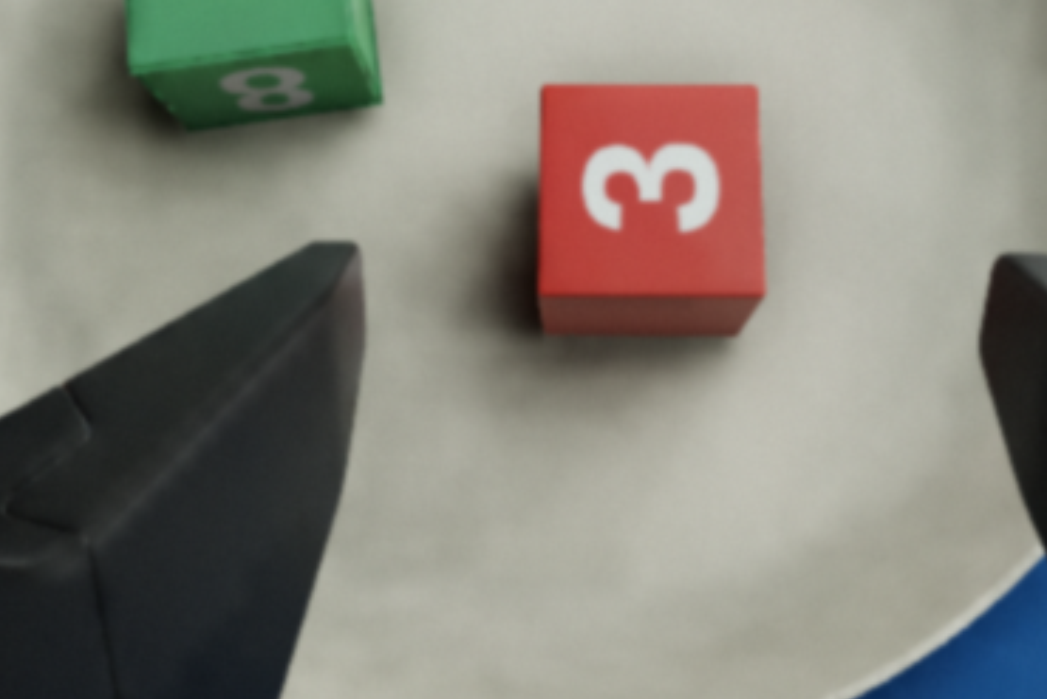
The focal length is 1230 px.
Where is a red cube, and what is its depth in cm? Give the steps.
Pixel: (640, 176)
Edges: (538, 210), (764, 210)
Span in the image = 764 - 538 = 226 px
Physical span ≈ 3.0 cm
Depth = focal length × physical span / span in the image = 1230 × 3.0 / 226 = 16.3 cm
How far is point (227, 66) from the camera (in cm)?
17.6
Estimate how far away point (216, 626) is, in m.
0.074
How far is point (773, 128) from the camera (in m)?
0.197
